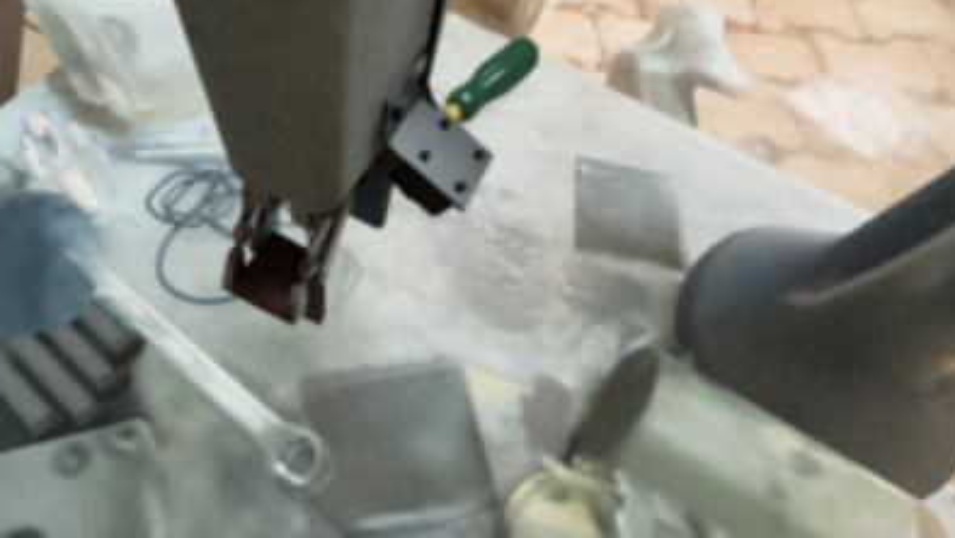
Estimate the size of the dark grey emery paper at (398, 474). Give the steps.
Real size ≈ 7.9 cm
Edges: (371, 380), (416, 535)
Size in the image = √((416 - 371)² + (535 - 380)²) = 161 px
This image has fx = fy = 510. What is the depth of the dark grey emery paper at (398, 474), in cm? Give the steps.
Distance from the camera = focal length · real size / size in the image = 510 · 7.9 / 161 = 25.0 cm
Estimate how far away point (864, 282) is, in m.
0.247
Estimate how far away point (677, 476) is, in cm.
22.3
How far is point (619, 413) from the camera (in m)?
0.248
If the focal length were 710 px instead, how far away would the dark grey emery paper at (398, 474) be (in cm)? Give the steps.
Distance from the camera = focal length · real size / size in the image = 710 · 7.9 / 161 = 34.8 cm
